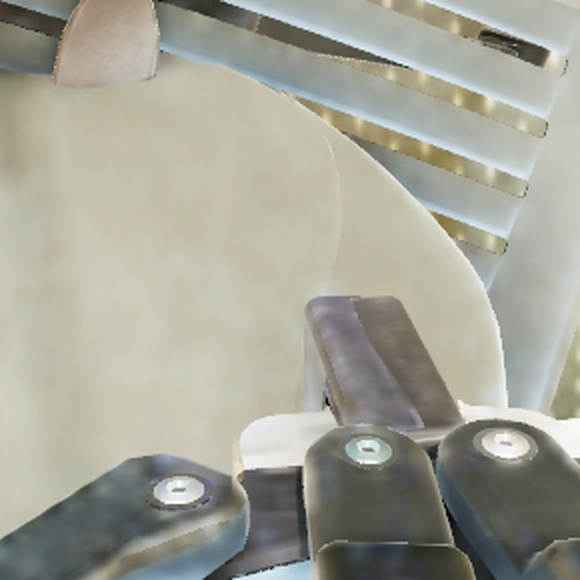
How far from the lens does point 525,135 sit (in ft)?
1.740

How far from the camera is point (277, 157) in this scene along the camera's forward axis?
489mm

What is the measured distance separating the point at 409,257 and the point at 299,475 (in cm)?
33.5

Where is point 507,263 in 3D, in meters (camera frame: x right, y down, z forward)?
(0.085, -0.010, 0.549)

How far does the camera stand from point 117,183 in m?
0.470

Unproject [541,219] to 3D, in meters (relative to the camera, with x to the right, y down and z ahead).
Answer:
(0.097, -0.027, 0.543)

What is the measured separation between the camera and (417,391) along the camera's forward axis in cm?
14.5

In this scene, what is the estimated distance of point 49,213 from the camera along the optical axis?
18.11 inches

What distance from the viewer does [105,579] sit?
4.25 inches

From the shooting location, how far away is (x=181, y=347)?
0.431 metres

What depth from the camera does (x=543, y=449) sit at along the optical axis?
12.9 cm

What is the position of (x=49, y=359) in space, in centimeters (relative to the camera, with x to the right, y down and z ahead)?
(-7.6, 2.2, 42.7)

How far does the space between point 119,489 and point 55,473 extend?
29.3cm

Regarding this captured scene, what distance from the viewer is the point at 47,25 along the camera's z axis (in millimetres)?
562
